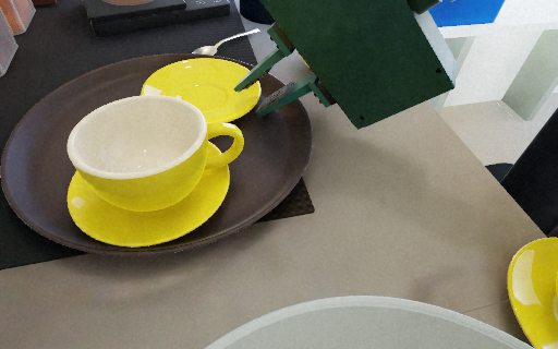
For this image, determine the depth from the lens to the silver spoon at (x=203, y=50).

about 0.467 m

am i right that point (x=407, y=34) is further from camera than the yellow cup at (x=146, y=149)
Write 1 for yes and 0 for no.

0

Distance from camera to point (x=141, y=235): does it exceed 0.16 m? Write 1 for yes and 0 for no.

1

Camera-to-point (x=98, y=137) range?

about 0.272 m

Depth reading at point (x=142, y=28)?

about 0.502 m

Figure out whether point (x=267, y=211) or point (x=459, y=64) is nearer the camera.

point (x=267, y=211)

